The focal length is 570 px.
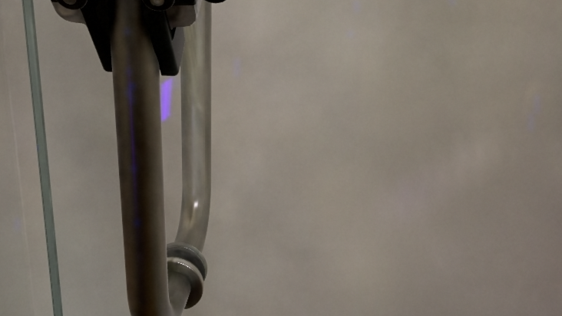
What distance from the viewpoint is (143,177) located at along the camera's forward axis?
0.753ft

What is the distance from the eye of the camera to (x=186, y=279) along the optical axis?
313 mm

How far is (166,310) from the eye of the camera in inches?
10.29

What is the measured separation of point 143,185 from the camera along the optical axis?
0.23m

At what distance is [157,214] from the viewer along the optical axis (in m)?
0.24

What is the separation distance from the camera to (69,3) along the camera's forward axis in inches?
7.60

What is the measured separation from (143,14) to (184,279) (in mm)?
159

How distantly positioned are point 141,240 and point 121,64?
7.6 cm

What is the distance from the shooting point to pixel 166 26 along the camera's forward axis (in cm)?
20.6

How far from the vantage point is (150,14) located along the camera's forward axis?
7.83 inches

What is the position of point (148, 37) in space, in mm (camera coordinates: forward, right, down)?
(211, -50, -45)

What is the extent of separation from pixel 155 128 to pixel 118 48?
0.116 feet

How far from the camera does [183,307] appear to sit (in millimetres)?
298

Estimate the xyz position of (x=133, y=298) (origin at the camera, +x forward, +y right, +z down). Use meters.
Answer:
(0.252, -0.066, 0.062)

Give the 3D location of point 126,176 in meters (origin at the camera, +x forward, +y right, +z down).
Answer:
(0.230, -0.064, 0.008)

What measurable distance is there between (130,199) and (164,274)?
0.137 feet
